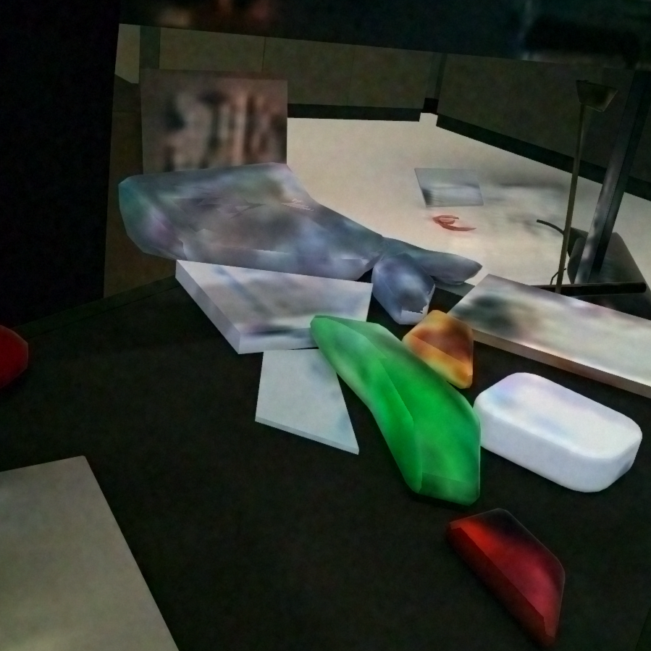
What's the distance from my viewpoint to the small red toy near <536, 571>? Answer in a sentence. The small red toy near <536, 571> is at a depth of 7.2 inches.
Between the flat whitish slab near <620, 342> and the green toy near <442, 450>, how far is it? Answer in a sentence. The flat whitish slab near <620, 342> lies at a distance from the green toy near <442, 450> of about 6.0 inches.
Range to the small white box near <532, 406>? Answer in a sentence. From where the picture was taken, the small white box near <532, 406> is about 9.8 inches away.
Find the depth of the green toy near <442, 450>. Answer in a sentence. The camera's distance to the green toy near <442, 450> comes out to 8.4 inches.
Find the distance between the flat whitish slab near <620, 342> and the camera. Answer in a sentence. Seen from the camera, the flat whitish slab near <620, 342> lies at a depth of 13.0 inches.
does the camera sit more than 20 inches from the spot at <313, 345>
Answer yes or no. no
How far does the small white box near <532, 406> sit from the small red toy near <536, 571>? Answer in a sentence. The vector from the small red toy near <536, 571> to the small white box near <532, 406> has a length of 3.0 inches.
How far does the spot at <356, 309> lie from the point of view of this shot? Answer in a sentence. Relative to the camera, the spot at <356, 309> sits at a depth of 12.6 inches.
